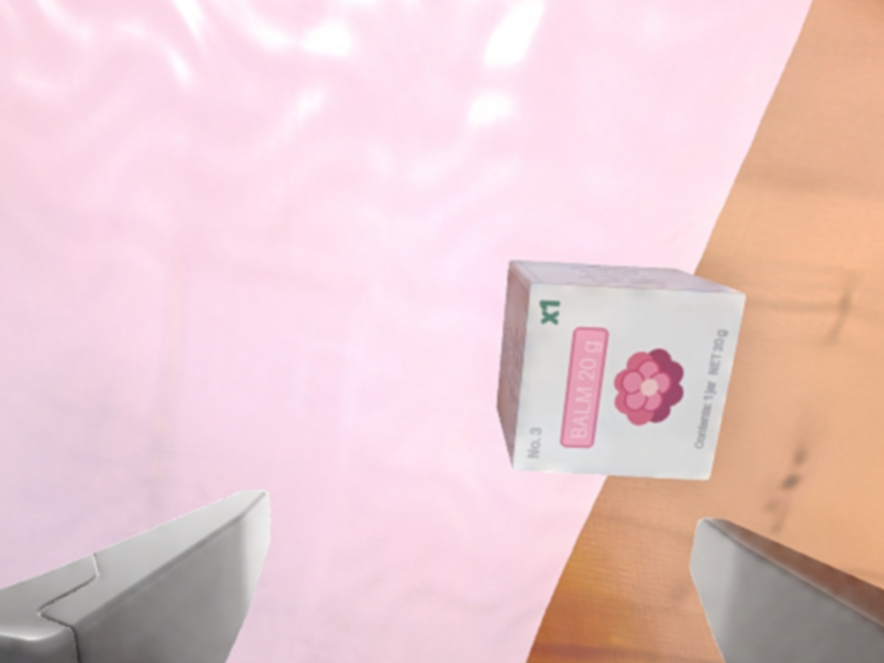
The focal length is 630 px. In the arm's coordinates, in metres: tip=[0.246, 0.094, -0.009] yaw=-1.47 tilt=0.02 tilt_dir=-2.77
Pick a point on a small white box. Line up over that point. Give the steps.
Small white box: at (643, 335)
Where the gripper would land: (464, 396)
Offset right in the image ≈ 0.034 m
Offset up in the image ≈ 0.030 m
Image right, in the arm's axes = (cos(yaw), sin(yaw)) = (cos(-1.47), sin(-1.47)) = (0.101, -0.995)
Image up, in the arm's axes = (-sin(yaw), cos(yaw)) = (0.995, 0.101)
Move = offset right · image right + offset up · image up = 0.034 · (0.101, -0.995) + 0.030 · (0.995, 0.101) = (0.033, -0.031) m
Target = tip + move = (0.246, 0.094) + (0.033, -0.031) = (0.279, 0.063) m
Length of the move = √(0.033² + (-0.031)²) = 0.045 m
Already lined up (within 0.02 m)? 0.045 ≥ 0.02, so no
